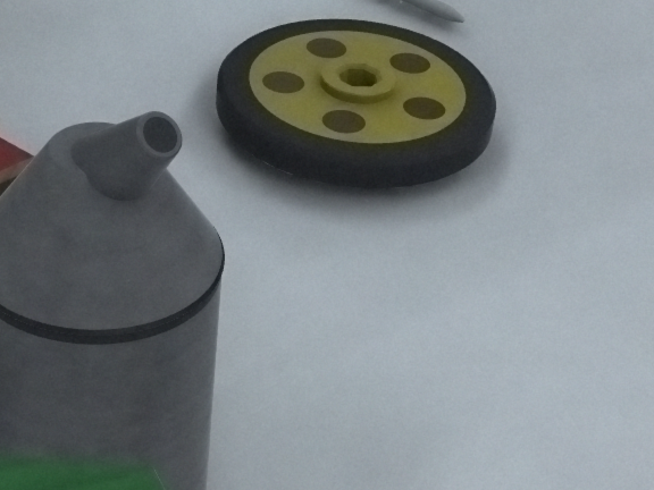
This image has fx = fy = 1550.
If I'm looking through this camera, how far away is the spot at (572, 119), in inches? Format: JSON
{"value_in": 18.2}
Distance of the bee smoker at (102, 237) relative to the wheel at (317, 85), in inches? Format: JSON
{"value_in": 7.8}
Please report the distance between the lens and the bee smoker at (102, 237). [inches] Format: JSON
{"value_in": 9.8}
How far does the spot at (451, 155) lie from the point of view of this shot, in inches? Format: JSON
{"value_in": 16.5}
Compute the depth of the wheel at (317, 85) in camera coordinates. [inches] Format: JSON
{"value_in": 17.2}
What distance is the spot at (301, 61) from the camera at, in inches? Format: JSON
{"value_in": 17.6}
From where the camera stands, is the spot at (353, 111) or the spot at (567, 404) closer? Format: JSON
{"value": "spot at (567, 404)"}
